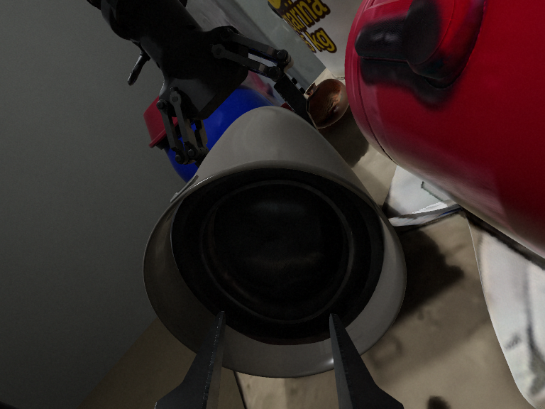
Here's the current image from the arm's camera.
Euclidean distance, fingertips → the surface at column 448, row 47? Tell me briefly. Estimated at 9.7 centimeters.
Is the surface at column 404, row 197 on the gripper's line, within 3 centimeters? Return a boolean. False
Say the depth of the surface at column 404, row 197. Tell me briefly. Close to 19.4 centimeters.
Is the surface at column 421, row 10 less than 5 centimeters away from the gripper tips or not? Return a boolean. False
